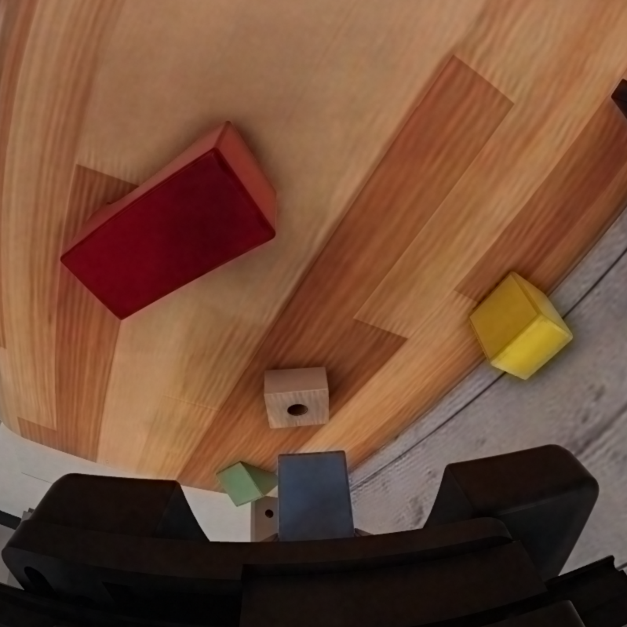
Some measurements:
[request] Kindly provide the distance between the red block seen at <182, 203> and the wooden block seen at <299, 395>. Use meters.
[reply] around 0.107m
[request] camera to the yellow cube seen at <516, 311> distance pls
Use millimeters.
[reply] around 142mm
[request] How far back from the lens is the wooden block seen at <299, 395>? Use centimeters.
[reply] around 17.5cm
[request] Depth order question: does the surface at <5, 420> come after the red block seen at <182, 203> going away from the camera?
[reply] yes
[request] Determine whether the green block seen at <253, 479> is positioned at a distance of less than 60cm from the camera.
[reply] yes
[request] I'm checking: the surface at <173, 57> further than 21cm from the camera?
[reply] no
